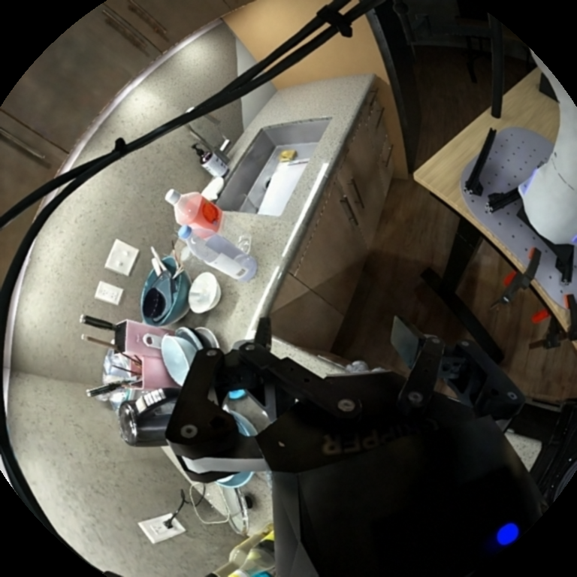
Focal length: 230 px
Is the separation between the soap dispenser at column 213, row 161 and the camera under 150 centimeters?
yes
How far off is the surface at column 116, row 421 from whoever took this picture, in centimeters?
64.4
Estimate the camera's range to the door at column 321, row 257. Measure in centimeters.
86.7
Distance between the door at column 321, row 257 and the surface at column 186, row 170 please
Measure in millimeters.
723
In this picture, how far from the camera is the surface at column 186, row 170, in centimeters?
90.8
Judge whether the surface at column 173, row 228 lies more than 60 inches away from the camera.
no
